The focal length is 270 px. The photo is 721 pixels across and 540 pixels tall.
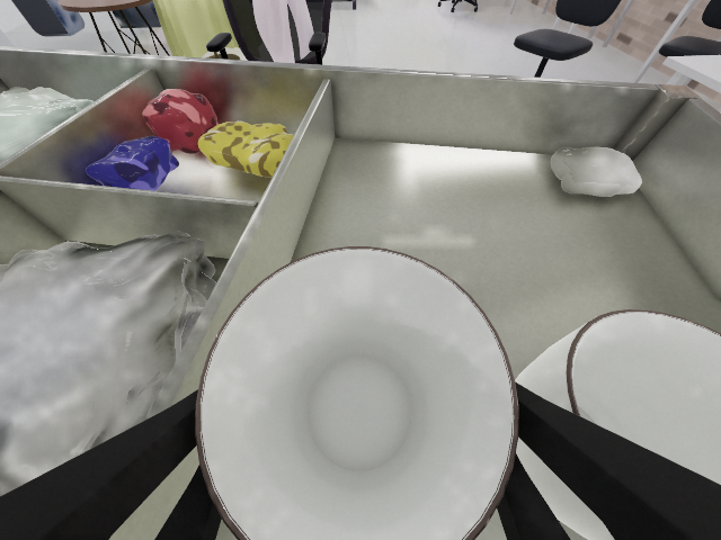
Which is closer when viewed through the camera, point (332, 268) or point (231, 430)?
point (231, 430)

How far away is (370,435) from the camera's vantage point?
126 millimetres

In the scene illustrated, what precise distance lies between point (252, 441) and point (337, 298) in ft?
0.181

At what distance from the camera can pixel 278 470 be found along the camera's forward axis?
89mm

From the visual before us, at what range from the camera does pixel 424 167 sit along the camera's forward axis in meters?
0.295

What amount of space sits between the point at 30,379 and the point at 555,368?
0.744 feet

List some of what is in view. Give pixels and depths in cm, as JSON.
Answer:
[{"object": "yellow snack packet", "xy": [250, 152], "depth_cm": 26.3}, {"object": "blue snack packet", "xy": [130, 163], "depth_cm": 23.7}, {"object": "white cup", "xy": [352, 415], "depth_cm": 13.1}]

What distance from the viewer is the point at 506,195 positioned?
269 millimetres

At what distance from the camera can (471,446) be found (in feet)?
0.252

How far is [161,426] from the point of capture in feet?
0.197

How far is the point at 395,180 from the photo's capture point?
0.922 feet

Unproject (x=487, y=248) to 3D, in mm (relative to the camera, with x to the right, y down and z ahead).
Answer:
(106, -18, 229)

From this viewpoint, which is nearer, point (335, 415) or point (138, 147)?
point (335, 415)

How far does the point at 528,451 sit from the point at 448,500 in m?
0.061

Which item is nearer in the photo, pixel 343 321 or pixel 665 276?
pixel 343 321

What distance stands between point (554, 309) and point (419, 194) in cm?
15.0

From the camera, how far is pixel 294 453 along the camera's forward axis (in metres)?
0.109

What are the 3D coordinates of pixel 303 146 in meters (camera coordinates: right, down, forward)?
(-0.045, -0.098, 0.217)
